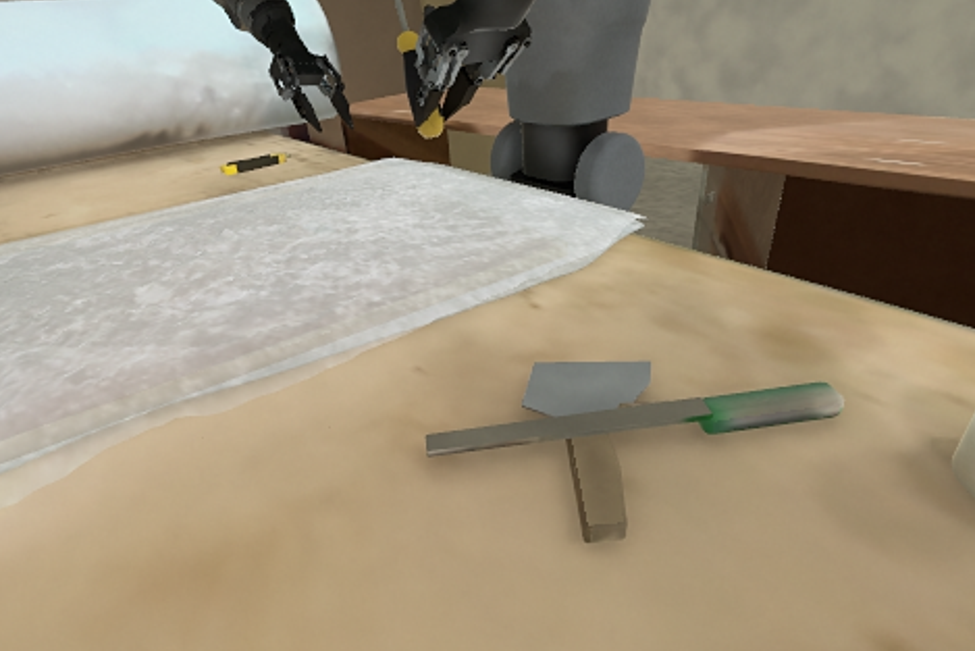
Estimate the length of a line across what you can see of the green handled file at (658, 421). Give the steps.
Physical size ≈ 29.0 cm
Edge pixels: (426, 451), (843, 398)
Size in the image = √((843 − 426)² + (451 − 398)²) = 420 px
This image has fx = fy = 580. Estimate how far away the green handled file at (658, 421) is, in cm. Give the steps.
Depth = focal length × physical size / size in the image = 580 × 29.0 / 420 = 40.0 cm
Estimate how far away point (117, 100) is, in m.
1.273
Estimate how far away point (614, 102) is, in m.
0.947
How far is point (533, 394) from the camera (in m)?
0.436
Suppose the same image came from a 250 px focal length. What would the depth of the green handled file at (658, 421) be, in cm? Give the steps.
Depth = focal length × physical size / size in the image = 250 × 29.0 / 420 = 17.3 cm
